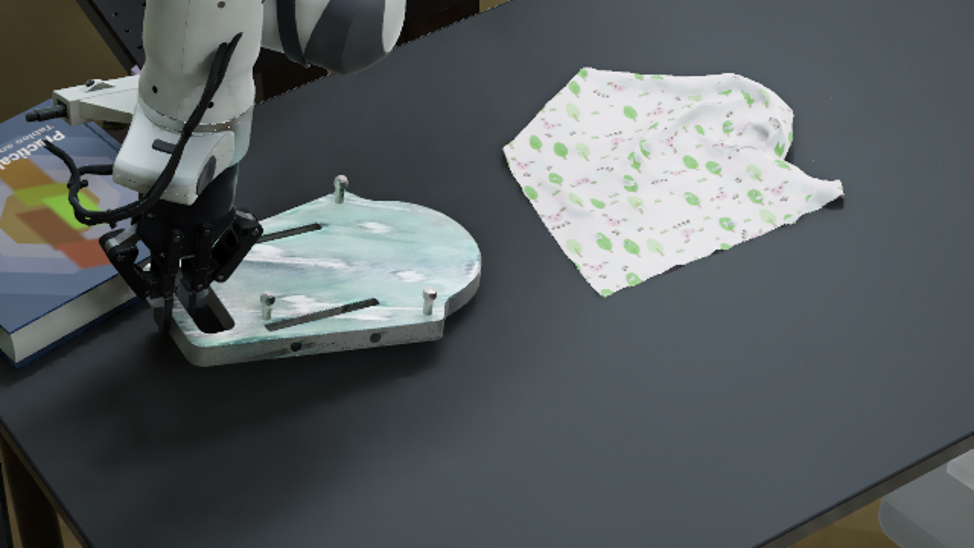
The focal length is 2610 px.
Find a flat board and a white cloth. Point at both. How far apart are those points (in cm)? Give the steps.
Flat board: pixel (292, 293), depth ~ 213.6 cm
White cloth: pixel (594, 140), depth ~ 234.1 cm
Offset across the image ~ 28.8 cm
Depth offset = 234.1 - 213.6 = 20.5 cm
Total distance = sqrt(offset across the image**2 + depth offset**2) = sqrt(28.8**2 + 20.5**2) = 35.4 cm
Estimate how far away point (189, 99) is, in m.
1.93
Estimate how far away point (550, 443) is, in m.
2.07
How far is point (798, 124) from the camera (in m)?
2.35
